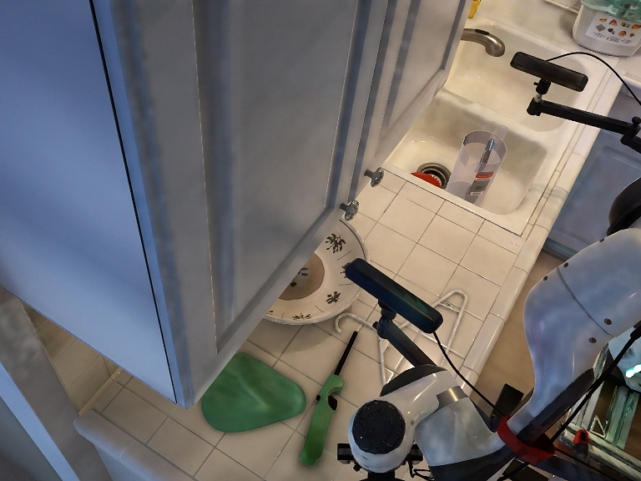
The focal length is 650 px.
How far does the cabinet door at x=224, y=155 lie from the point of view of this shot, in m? 0.54 metres.
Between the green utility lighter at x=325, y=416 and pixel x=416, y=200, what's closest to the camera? The green utility lighter at x=325, y=416.
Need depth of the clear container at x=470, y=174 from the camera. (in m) 1.81 metres.
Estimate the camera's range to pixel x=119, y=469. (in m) 1.39 metres.
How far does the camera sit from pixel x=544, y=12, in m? 2.23 metres.
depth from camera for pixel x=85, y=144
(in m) 0.46 metres.
